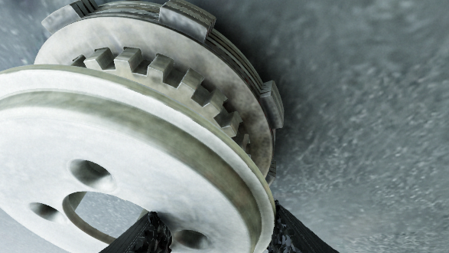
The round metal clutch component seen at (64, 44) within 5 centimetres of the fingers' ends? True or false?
false
